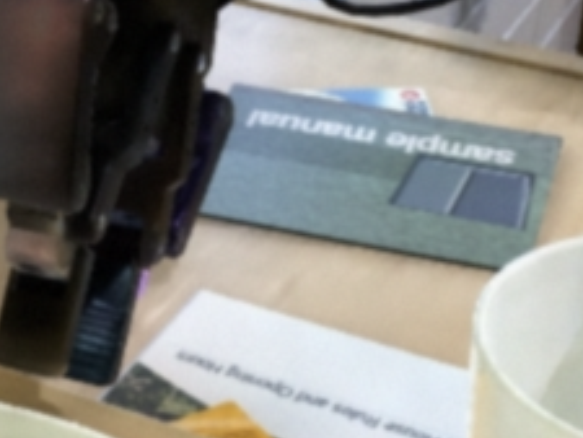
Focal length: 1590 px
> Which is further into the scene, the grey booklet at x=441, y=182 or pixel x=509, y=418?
The grey booklet at x=441, y=182.
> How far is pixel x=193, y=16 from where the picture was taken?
~48.2 centimeters.
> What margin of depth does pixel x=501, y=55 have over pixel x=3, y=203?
~12.5 centimeters.
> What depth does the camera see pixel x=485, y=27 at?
~144.1 centimeters.
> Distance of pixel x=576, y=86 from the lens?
~76.8 centimeters.
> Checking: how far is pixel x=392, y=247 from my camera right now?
~64.0 centimeters.
